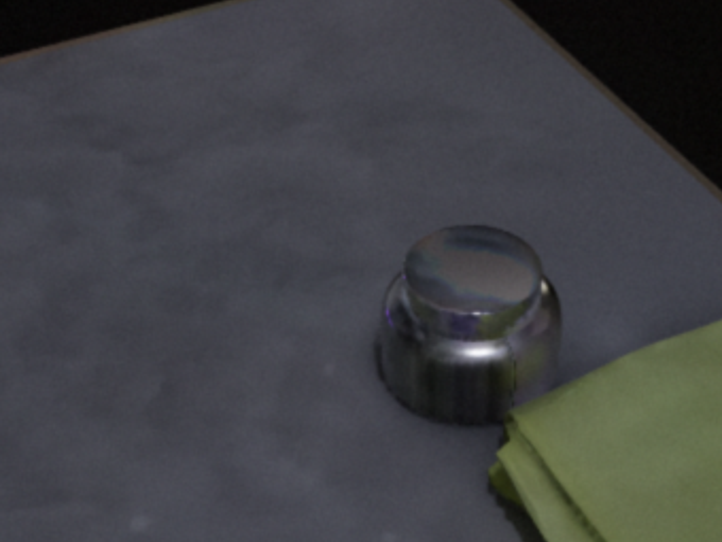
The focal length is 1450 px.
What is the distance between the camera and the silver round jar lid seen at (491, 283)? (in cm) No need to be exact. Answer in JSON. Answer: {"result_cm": 63}
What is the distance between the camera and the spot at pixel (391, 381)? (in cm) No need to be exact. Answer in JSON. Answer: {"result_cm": 66}
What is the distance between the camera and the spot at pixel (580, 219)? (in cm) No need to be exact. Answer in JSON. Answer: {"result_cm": 76}
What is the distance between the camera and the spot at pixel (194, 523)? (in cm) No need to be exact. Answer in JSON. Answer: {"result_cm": 61}
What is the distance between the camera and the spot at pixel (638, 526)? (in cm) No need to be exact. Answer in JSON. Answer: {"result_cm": 57}
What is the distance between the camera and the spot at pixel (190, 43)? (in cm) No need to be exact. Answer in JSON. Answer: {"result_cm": 90}
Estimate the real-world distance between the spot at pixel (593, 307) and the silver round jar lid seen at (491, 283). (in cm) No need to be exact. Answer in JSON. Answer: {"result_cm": 10}
